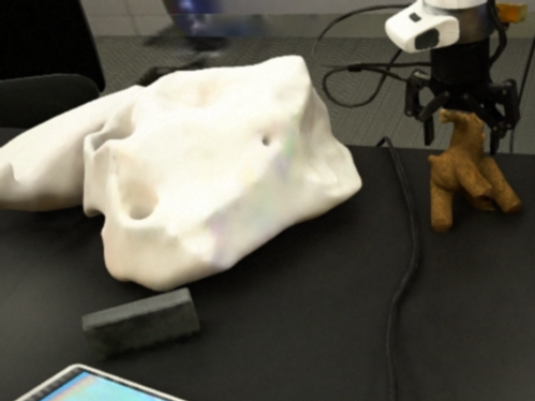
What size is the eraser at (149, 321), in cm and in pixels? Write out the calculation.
Actual size ≈ 12.8 cm
Opposite edges: (86, 340), (195, 309)
Size in the image = √((195 − 86)² + (340 − 309)²) = 113 px
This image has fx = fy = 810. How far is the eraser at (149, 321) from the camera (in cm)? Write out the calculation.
Distance = focal length × actual size / size in the image = 810 × 12.8 / 113 = 91.8 cm
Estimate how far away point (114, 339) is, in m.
0.951
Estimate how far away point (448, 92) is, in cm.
104.3
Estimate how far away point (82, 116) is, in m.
1.160
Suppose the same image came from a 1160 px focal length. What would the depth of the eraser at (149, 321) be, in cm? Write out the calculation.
Distance = focal length × actual size / size in the image = 1160 × 12.8 / 113 = 131.4 cm
